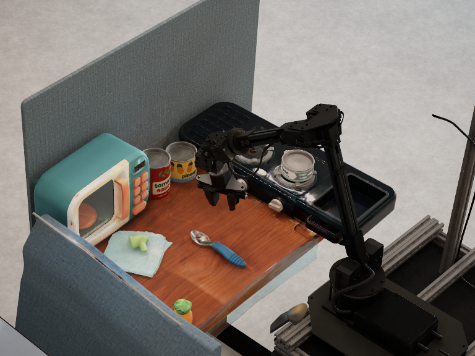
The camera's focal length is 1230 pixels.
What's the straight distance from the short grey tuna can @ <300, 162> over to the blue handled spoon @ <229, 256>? approximately 0.27 m
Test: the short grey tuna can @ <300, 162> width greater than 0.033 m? yep
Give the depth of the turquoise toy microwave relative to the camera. approximately 2.25 m
